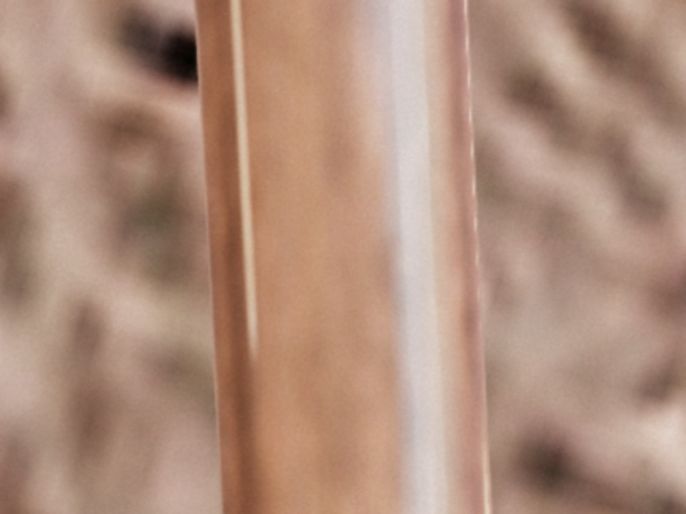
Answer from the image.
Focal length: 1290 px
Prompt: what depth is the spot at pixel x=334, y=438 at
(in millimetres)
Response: 89 mm

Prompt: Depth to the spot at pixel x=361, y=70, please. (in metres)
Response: 0.090 m

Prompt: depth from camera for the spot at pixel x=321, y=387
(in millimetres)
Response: 89 mm

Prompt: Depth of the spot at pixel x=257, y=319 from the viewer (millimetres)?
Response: 92 mm

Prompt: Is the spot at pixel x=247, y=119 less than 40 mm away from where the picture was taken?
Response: no

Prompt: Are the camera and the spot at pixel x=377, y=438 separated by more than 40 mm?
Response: yes

